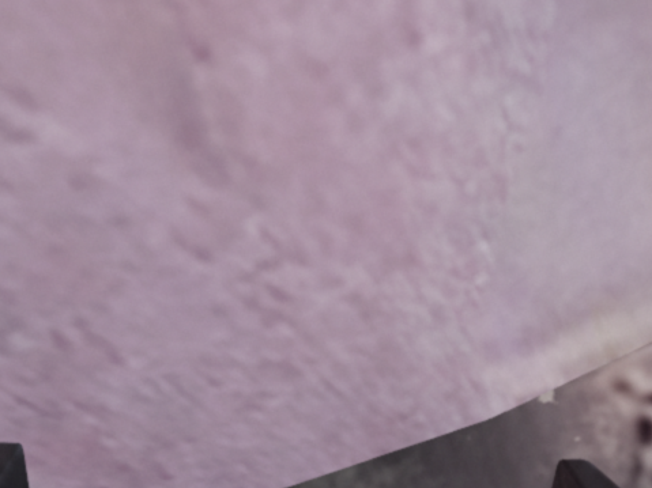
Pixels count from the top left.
Q: Estimate how far from the lens point (x=648, y=299) is.
Options: 0.356 m | 0.195 m | 0.107 m | 0.648 m
A: 0.356 m
Q: camera to point (x=395, y=427) distance pls
Options: 1.415 m | 2.739 m | 0.377 m | 0.731 m
A: 0.377 m
Q: How far into the scene is point (x=128, y=408), counting from the camera?
Options: 0.113 m | 0.338 m | 0.195 m | 0.065 m
A: 0.338 m
Q: Who's farther from the camera here, point (x=406, y=78) or point (x=430, y=471)?
Options: point (x=430, y=471) | point (x=406, y=78)
A: point (x=430, y=471)
Q: Point (x=320, y=390) — depth?
Options: 0.352 m | 0.161 m | 0.073 m
A: 0.352 m
